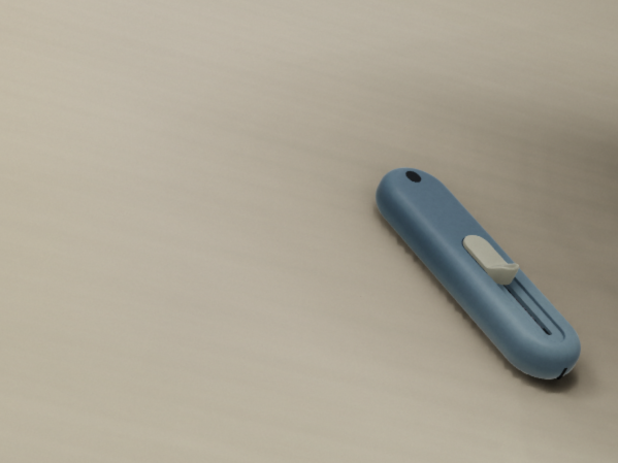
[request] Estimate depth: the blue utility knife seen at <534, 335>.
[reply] 93.2 cm
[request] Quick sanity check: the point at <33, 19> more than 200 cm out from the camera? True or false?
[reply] false
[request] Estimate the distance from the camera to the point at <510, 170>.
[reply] 103.9 cm
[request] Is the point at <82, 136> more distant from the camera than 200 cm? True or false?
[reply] false
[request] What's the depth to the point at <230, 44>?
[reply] 102.8 cm
